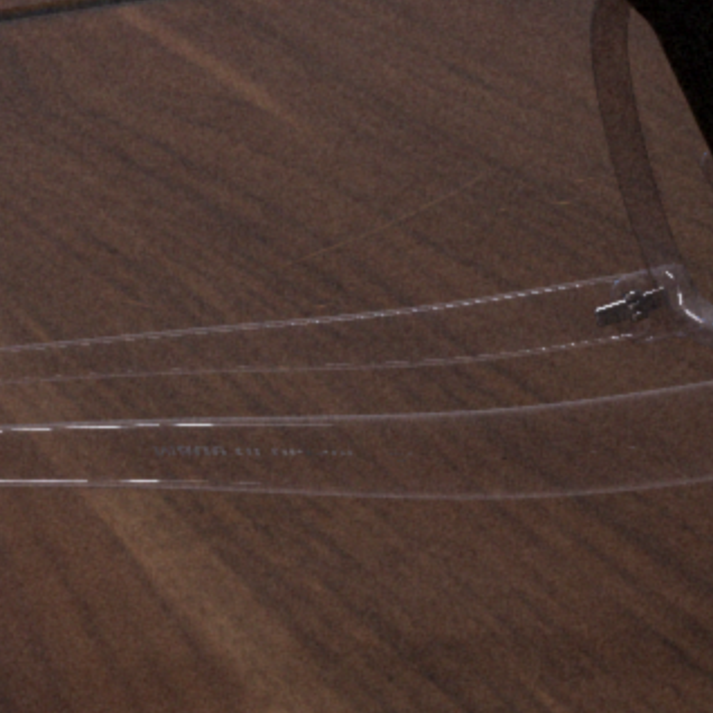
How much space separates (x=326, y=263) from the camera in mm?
593

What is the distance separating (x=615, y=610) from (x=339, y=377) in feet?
0.369

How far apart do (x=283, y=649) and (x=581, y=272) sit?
169mm

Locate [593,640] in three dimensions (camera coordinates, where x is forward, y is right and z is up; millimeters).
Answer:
(420, 32, -39)

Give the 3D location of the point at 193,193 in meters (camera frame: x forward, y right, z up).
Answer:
(0.646, -0.034, 0.034)

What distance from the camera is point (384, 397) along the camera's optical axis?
1.700ft

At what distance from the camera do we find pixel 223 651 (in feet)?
1.397

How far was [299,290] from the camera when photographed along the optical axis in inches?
22.75

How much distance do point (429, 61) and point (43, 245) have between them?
155 millimetres

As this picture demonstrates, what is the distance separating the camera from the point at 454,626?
0.428m

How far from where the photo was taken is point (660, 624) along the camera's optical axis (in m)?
0.424

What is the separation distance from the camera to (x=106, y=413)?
1.710 ft

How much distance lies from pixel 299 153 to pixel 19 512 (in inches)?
8.08

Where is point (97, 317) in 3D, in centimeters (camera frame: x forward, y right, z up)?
(57.1, -4.8, 0.7)

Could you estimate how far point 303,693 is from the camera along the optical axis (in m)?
0.411

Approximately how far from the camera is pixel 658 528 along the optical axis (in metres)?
0.456

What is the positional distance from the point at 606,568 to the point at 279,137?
10.20 inches

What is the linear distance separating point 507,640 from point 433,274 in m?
0.168
